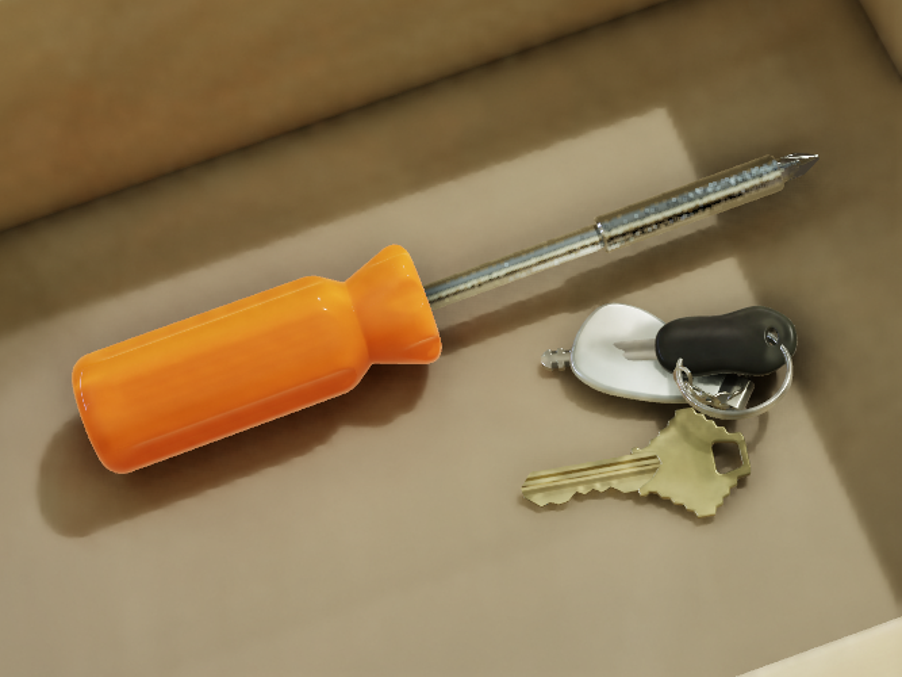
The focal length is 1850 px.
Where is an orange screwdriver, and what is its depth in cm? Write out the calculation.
Position in the image: (214, 362)
Edges: (82, 422), (817, 155)
Size in pixels = √((817 - 82)² + (422 - 155)²) = 782 px
True size ≈ 19.0 cm
Distance = focal length × true size / size in pixels = 1850 × 19.0 / 782 = 44.9 cm
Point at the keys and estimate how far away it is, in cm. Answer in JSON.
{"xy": [648, 358], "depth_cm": 45.0}
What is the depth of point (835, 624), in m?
0.423
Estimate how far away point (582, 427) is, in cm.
45.1
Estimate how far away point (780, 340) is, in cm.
44.3
